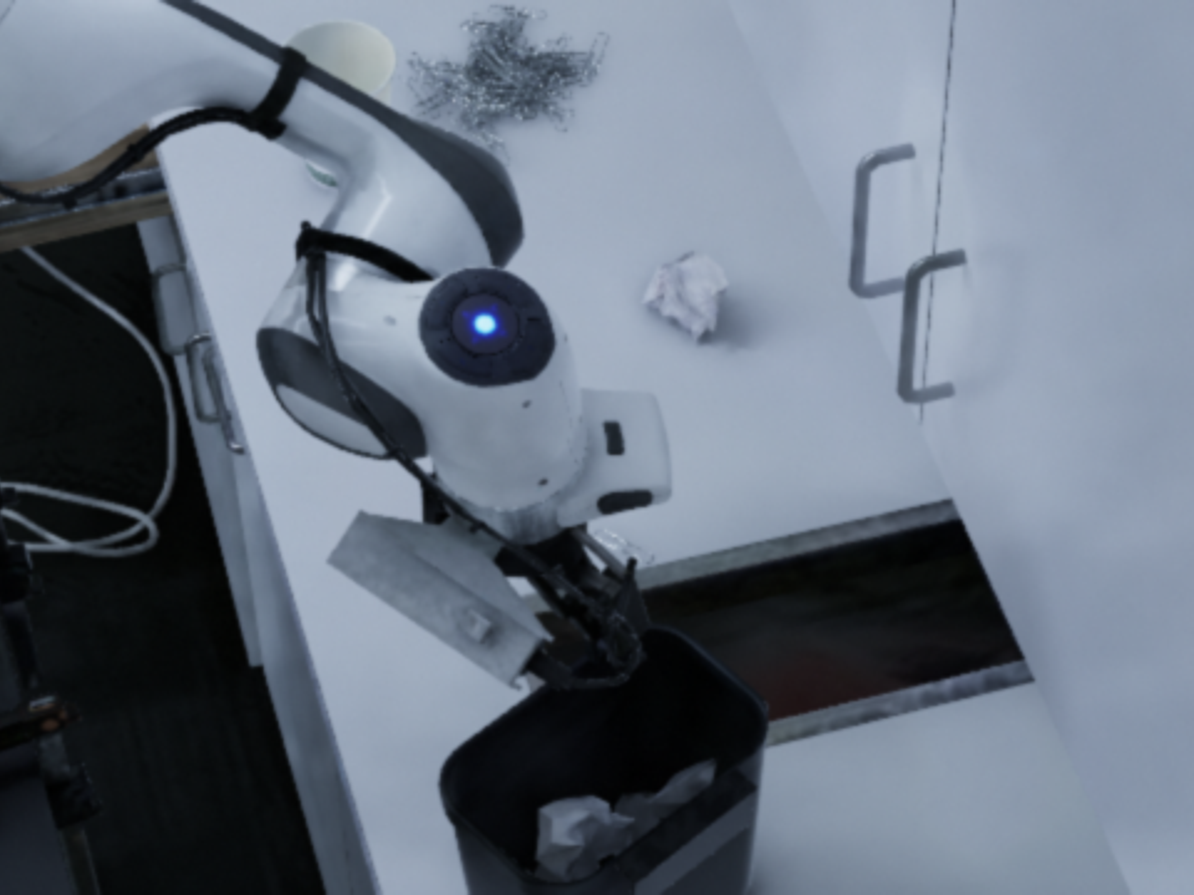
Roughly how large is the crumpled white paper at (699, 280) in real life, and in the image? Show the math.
Actual span ~ 5.0 cm
Opposite edges: (674, 315), (714, 261)
Span in the image = sqrt((714 - 674)**2 + (315 - 261)**2) = 67 px
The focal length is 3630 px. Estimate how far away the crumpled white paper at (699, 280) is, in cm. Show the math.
Distance from the camera = focal length * actual span / span in the image = 3630 * 5.0 / 67 = 270.9 cm
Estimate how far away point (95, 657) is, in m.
3.475
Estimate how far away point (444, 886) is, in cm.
230.0
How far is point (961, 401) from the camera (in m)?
1.847
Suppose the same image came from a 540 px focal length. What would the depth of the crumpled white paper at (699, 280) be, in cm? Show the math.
Distance from the camera = focal length * actual span / span in the image = 540 * 5.0 / 67 = 40.3 cm
